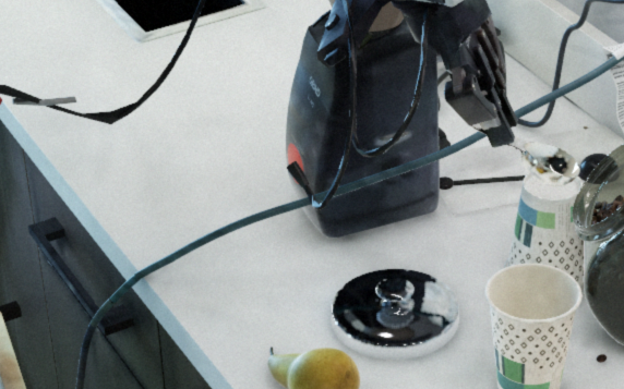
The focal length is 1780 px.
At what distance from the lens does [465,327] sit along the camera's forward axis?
5.889ft

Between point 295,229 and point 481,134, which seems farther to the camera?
point 295,229

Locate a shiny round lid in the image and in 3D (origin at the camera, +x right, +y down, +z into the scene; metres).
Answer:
(383, 300), at (0.072, 0.107, 1.799)

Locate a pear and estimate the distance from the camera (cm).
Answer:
(313,380), 165.7 cm

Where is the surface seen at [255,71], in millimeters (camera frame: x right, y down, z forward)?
(-70, -154, 2225)

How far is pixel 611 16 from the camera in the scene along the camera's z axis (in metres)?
2.044

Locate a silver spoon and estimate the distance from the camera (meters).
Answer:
(562, 170), 1.696 meters

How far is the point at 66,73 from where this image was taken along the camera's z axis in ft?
7.336

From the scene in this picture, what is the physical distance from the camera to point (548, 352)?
165.1 centimetres

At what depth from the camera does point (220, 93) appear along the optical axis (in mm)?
2185

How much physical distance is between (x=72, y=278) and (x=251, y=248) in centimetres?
26.5

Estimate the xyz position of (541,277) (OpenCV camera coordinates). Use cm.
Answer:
(21.8, 7.9, 169.3)

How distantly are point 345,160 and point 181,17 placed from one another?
3.866 feet

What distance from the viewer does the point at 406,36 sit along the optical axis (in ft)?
5.972

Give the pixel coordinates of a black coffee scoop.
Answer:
(445, 184)

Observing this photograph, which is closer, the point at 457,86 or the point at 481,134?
the point at 457,86

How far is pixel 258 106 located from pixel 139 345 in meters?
0.337

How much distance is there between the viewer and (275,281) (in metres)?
1.868

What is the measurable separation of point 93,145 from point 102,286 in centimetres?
16.6

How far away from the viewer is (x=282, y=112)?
2.143 m

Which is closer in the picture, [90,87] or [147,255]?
[147,255]
